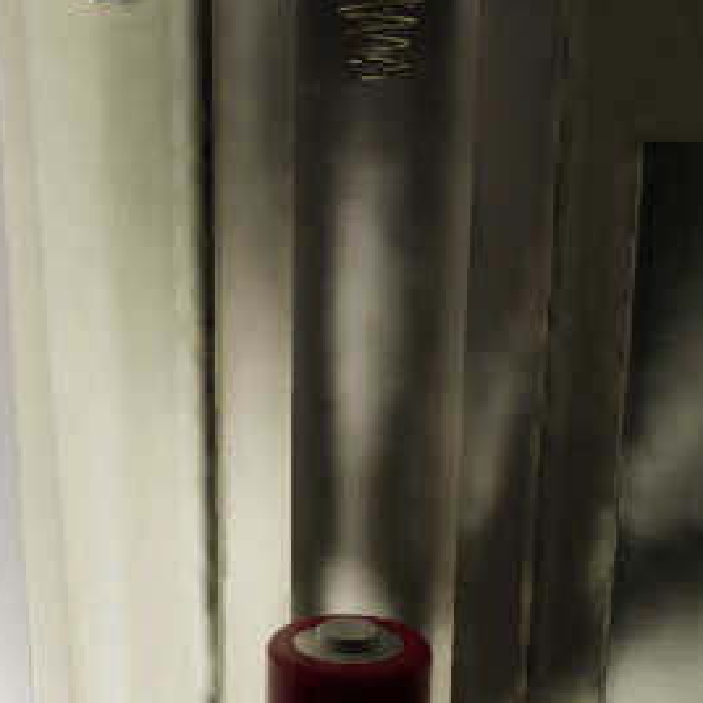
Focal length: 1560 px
<question>what's the real distance pixel (302, 331) to pixel (142, 182)</question>
<answer>2.7 centimeters</answer>
<question>Range to pixel (30, 200)?</question>
<answer>14.4 centimeters</answer>
<question>Looking at this photo, what's the depth of pixel (142, 182)?</question>
<answer>13.7 centimeters</answer>
<question>Pixel (234, 350) to pixel (570, 9), how far?</question>
<answer>4.1 centimeters</answer>
